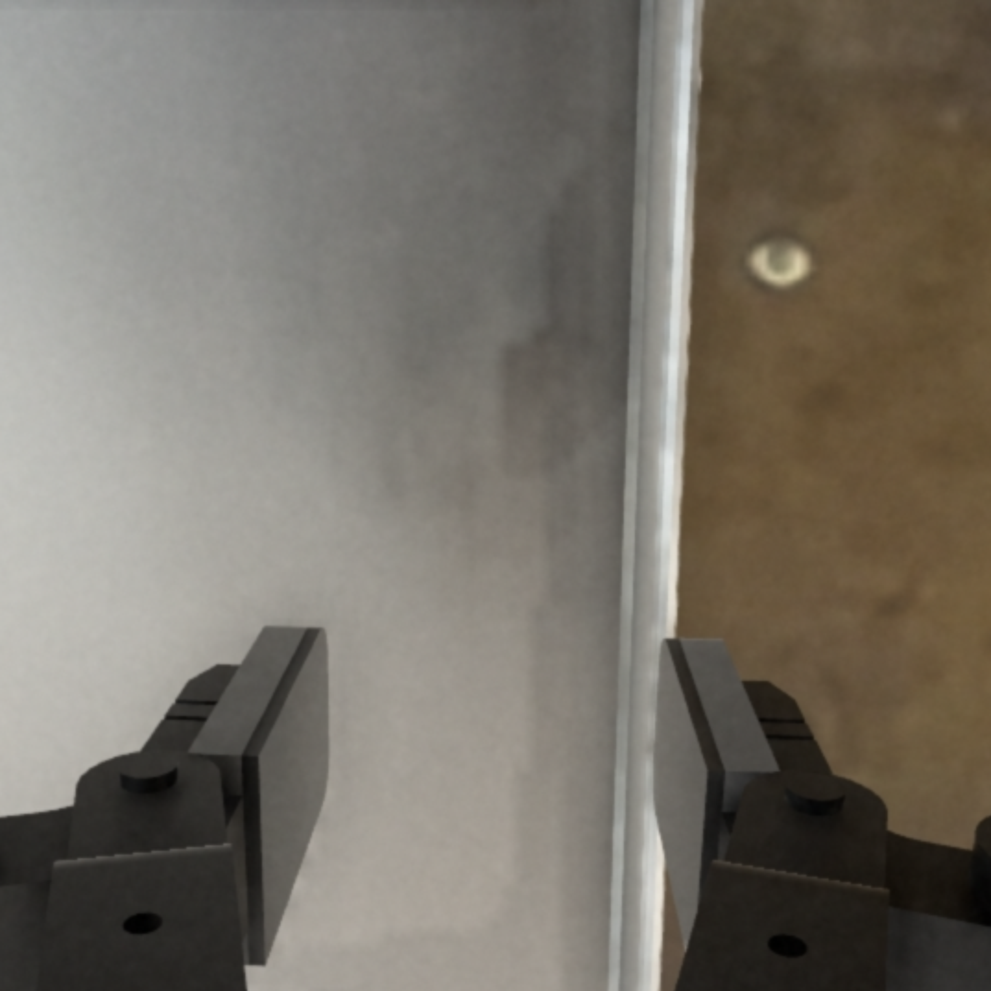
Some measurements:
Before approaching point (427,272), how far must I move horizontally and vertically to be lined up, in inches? 0.4 left / 1.9 up
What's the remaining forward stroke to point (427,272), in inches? 1.6
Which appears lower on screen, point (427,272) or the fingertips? the fingertips
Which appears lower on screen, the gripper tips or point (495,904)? point (495,904)
